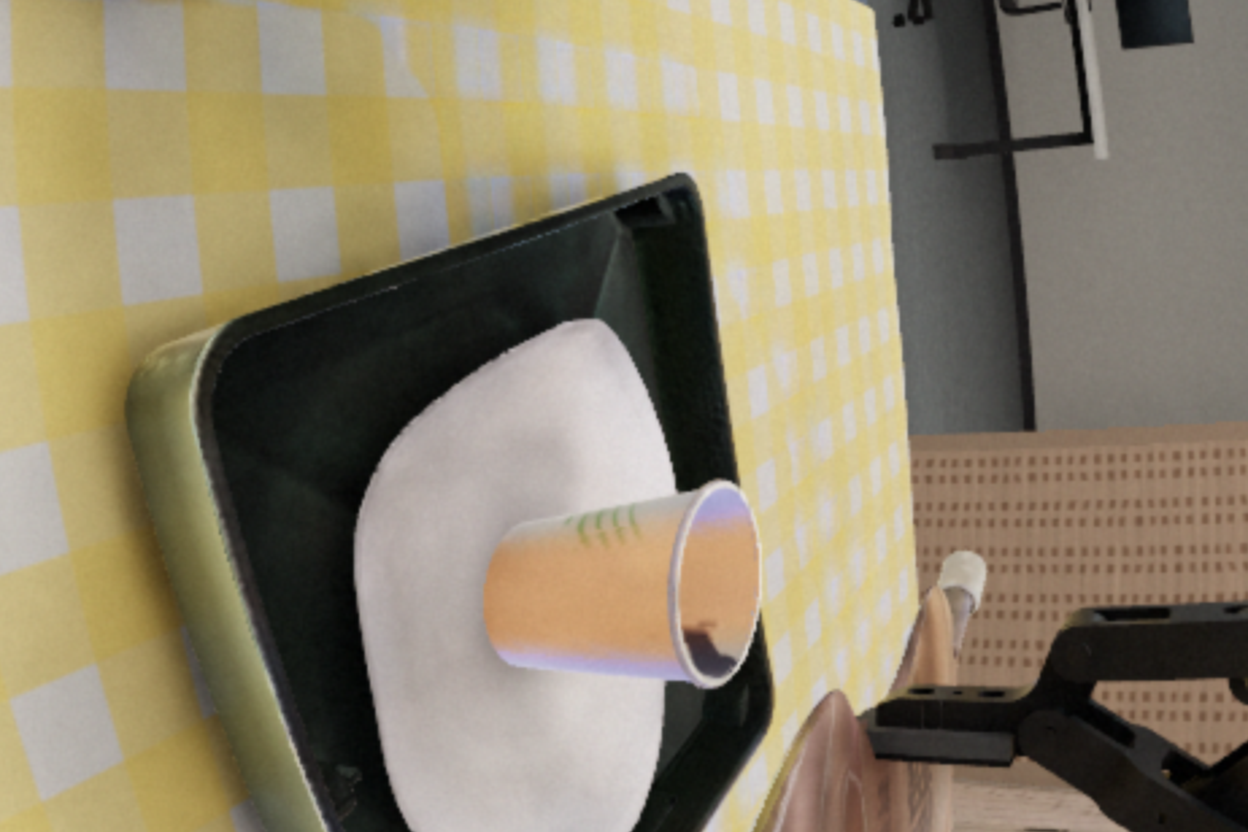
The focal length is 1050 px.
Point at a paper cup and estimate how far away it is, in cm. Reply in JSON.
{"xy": [622, 565], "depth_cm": 32.5}
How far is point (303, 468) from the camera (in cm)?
27.9
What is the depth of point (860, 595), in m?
0.746
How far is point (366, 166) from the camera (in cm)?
31.4
